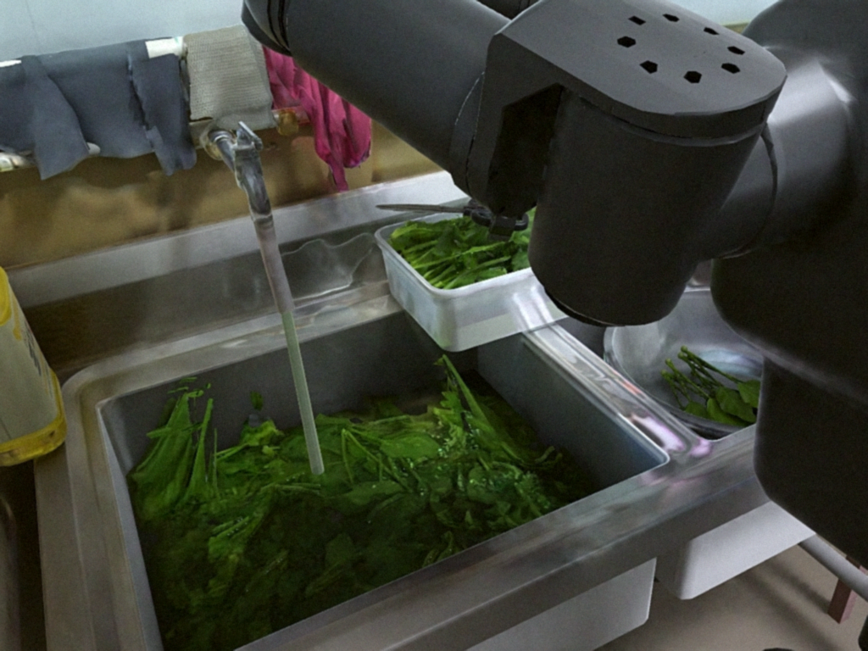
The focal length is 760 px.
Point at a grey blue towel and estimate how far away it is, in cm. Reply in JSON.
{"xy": [75, 97], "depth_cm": 80.8}
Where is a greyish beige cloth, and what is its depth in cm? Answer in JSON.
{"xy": [225, 74], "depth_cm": 85.3}
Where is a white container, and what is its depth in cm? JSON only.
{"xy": [512, 305], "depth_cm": 94.2}
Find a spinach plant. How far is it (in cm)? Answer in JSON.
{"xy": [748, 394], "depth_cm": 112.9}
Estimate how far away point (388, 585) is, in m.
0.654
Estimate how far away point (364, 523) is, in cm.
89.5
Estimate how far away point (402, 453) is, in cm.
98.4
